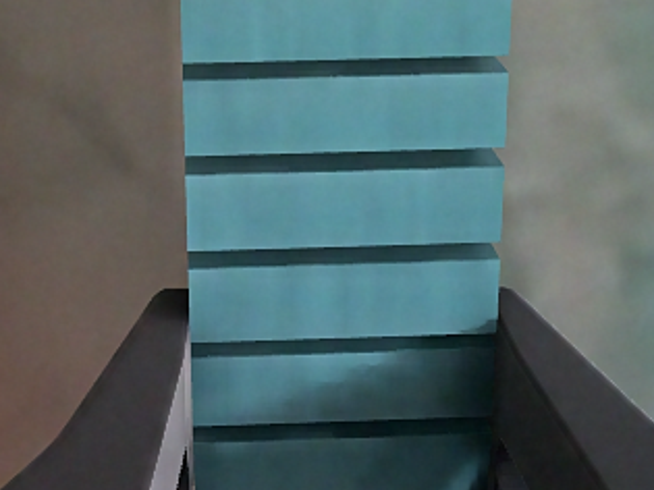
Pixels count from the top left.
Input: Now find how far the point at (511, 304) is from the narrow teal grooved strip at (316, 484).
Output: Approx. 0.9 inches
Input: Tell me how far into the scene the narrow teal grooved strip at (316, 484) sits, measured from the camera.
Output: Approx. 5.1 inches
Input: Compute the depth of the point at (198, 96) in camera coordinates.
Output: Approx. 4.6 inches
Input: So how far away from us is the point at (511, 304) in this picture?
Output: Approx. 5.1 inches
